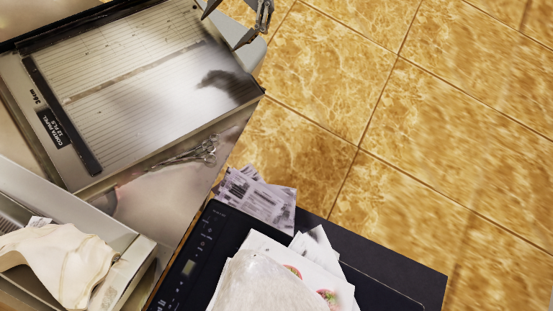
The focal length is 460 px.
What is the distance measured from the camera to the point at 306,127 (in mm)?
1987

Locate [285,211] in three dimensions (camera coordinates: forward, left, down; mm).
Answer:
(1017, -20, 123)

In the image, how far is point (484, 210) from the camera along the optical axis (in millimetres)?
2024

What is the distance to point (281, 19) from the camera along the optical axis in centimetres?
218.0

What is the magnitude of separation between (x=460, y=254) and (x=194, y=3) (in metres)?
1.48

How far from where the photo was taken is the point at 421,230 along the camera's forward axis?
6.307 feet

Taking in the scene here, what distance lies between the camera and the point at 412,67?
224.4 cm

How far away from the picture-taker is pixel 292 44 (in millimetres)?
2137

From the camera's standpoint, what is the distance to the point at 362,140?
6.645 ft

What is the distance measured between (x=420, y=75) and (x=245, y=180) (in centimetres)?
150.5

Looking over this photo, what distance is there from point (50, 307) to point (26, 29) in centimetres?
60.3

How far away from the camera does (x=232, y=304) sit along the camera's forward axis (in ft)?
2.13

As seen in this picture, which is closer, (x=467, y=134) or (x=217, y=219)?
(x=217, y=219)

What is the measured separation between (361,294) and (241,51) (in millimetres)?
1164

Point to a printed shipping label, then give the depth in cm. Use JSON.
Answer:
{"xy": [250, 168], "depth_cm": 103.9}

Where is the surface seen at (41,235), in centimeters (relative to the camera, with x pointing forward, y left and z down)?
(70.2, 35.7, 12.2)

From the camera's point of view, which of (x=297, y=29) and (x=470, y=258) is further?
(x=297, y=29)

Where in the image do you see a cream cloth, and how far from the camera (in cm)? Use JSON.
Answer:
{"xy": [42, 249], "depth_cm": 67.8}
